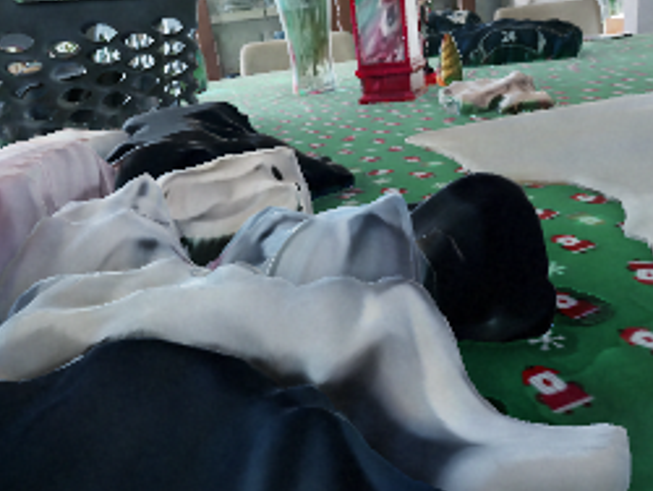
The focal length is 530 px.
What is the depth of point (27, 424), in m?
0.127
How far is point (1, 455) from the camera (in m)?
0.124
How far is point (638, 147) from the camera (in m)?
0.361
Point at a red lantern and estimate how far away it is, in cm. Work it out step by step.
Location: (377, 50)
Edges: (353, 31), (420, 27)
Apparent size = √((420 − 353)² + (31 − 27)²) = 67 px
Real size ≈ 9.7 cm
Depth = focal length × real size / apparent size = 530 × 9.7 / 67 = 76.7 cm
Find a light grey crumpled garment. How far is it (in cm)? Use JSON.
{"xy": [333, 236], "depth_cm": 14.4}
